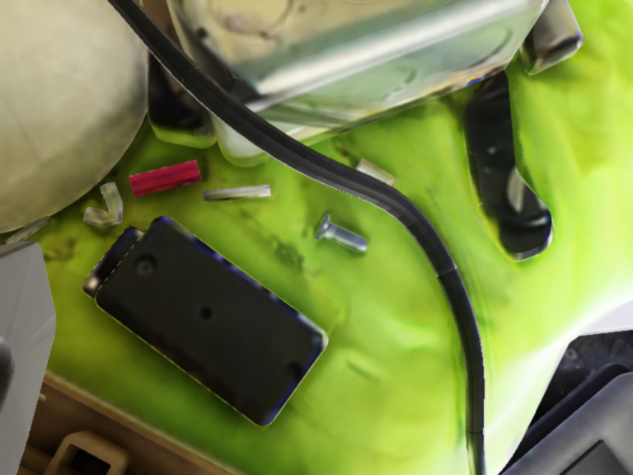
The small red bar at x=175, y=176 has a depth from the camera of 21.8 cm.
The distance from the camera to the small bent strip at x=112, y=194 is 21.9 cm.
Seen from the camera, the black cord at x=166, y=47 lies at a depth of 17.1 cm.
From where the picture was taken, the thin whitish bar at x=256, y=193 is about 22.2 cm away.
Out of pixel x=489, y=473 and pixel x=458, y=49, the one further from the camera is pixel x=489, y=473.
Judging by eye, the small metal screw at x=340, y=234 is 21.9 cm from the camera.
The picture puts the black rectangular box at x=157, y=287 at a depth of 19.7 cm.
